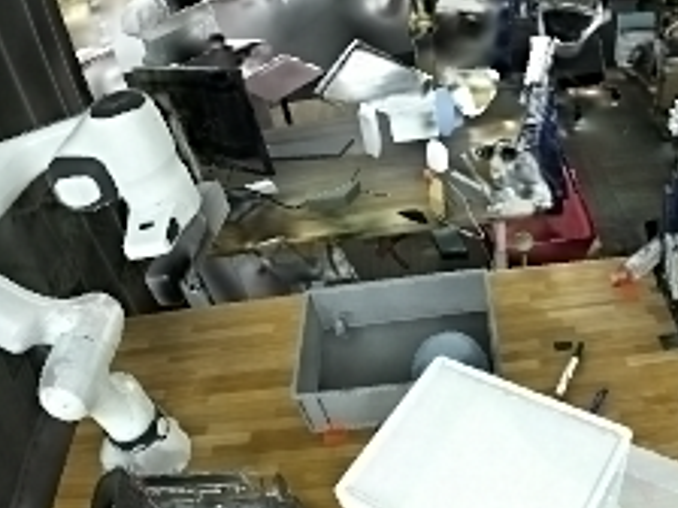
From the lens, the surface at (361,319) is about 4.7 feet away.
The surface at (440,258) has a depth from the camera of 8.8 feet.
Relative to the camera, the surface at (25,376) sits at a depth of 4.4 feet.
